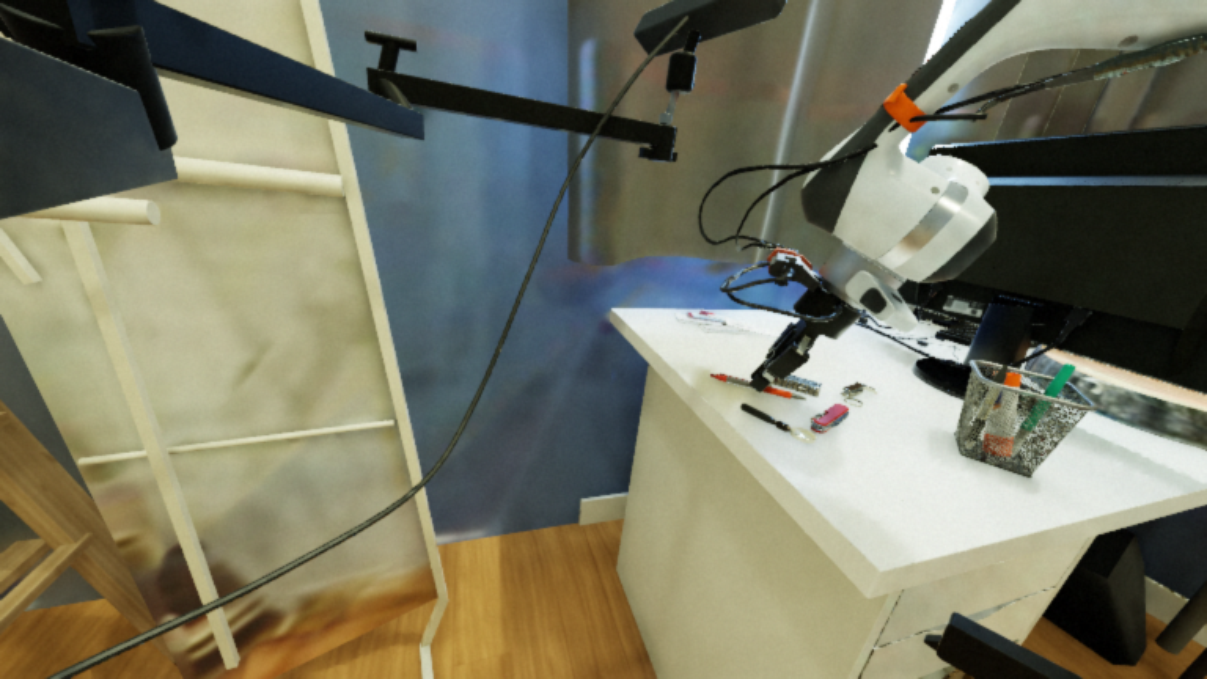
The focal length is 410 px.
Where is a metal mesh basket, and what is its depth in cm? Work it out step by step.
Position in the image: (1014, 464)
Edges: (1012, 472), (1037, 372)
Size in the image = sqrt((1037 - 1012)**2 + (472 - 372)**2) = 103 px
Actual size ~ 13.7 cm
Distance from the camera = focal length * actual size / size in the image = 410 * 13.7 / 103 = 54.5 cm
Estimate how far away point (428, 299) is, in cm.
90.1
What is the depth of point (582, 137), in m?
0.722
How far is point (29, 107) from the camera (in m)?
0.073
